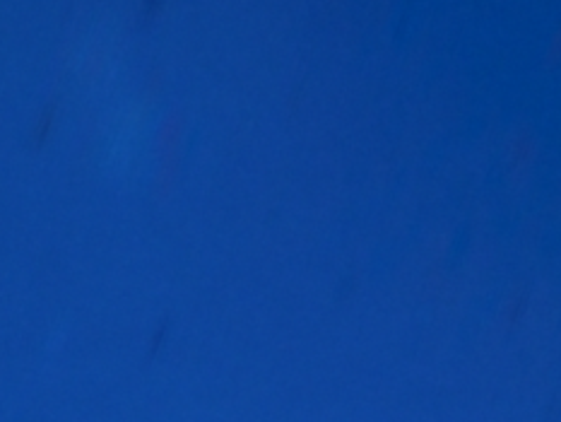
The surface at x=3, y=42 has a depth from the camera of 0.203 meters.
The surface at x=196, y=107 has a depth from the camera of 0.205 meters.
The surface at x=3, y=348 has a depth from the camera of 0.201 meters.
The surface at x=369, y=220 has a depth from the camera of 0.205 meters.
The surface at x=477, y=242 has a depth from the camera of 0.206 meters.
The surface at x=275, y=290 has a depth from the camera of 0.204 meters.
